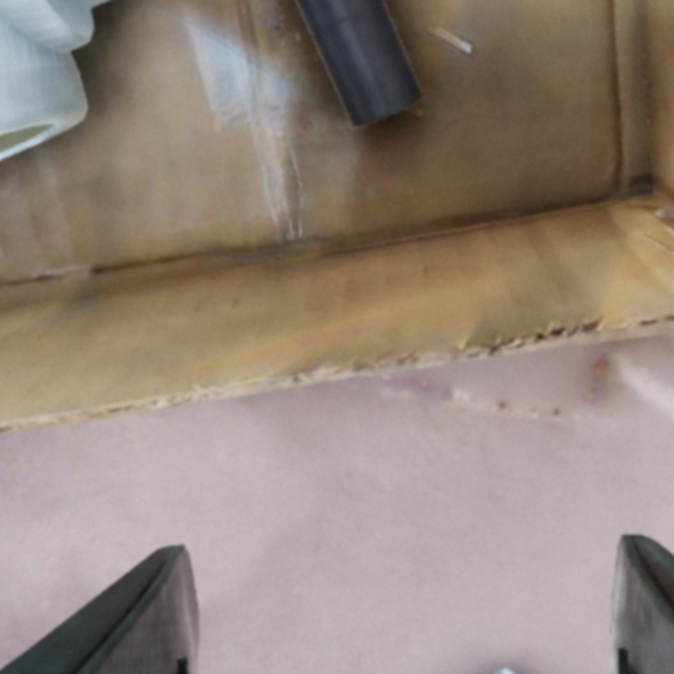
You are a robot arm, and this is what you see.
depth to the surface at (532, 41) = 173 millimetres
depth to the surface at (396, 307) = 153 millimetres
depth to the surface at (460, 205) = 188 millimetres
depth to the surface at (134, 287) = 200 millimetres
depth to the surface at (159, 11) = 178 millimetres
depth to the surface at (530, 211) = 187 millimetres
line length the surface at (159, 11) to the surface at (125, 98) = 21 millimetres
